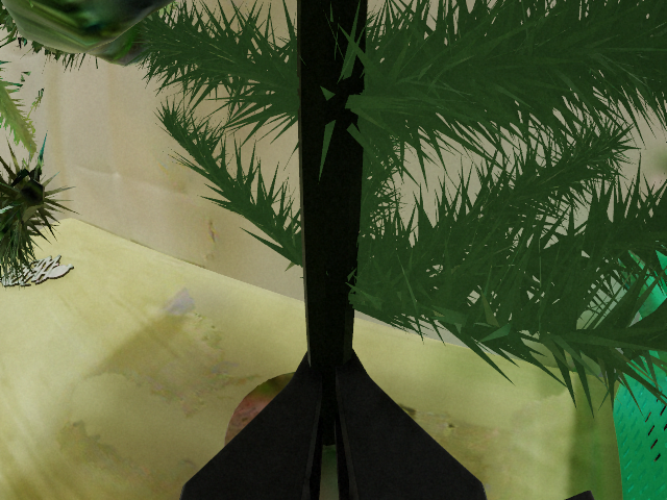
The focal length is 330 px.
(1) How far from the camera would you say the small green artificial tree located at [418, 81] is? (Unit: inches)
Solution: About 1.8 inches.
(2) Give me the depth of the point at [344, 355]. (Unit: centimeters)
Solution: About 8.0 centimeters.
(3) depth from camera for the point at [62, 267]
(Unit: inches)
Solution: About 10.4 inches.
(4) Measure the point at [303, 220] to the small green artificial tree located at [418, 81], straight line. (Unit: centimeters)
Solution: About 3.2 centimeters.
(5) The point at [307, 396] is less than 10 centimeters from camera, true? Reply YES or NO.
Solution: YES.
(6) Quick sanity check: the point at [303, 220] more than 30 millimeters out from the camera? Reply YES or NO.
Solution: YES.
